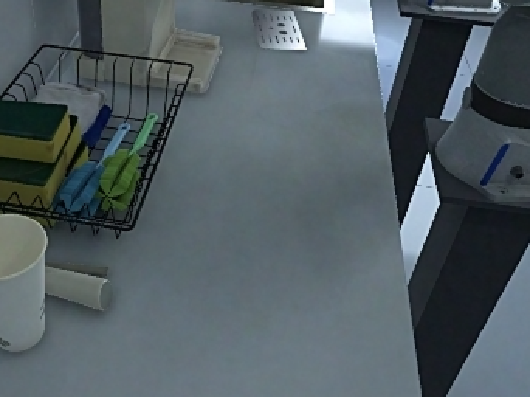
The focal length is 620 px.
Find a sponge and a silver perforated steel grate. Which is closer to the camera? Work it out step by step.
Sponge: pixel (45, 141), depth ≈ 74.1 cm
Silver perforated steel grate: pixel (292, 34), depth ≈ 125.4 cm
Compare the depths: 74.1 < 125.4
Answer: sponge
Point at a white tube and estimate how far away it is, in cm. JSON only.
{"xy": [86, 289], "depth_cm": 69.1}
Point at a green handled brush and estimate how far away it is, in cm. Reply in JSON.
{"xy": [118, 182], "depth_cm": 77.9}
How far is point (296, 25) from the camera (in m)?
1.29
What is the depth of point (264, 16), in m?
1.32
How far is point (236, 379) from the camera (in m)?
0.65
